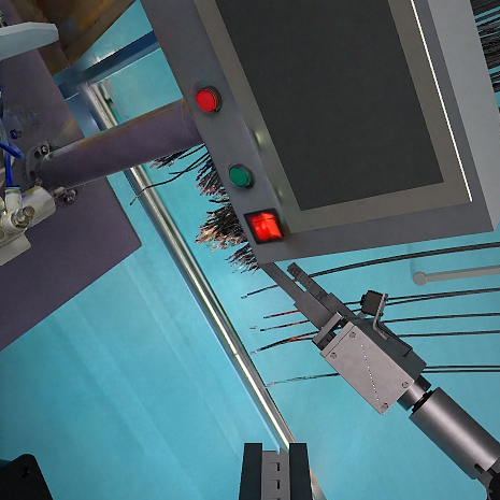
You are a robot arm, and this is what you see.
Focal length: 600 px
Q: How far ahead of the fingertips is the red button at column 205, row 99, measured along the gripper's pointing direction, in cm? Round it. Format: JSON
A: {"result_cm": 33}
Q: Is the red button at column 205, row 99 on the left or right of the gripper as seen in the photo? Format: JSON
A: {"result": "left"}
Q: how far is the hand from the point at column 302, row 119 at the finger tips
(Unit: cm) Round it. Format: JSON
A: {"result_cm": 30}
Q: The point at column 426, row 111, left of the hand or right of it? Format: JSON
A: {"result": "right"}
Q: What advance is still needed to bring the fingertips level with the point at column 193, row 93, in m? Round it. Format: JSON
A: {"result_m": 0.34}
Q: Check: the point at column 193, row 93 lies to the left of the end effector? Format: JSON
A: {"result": true}
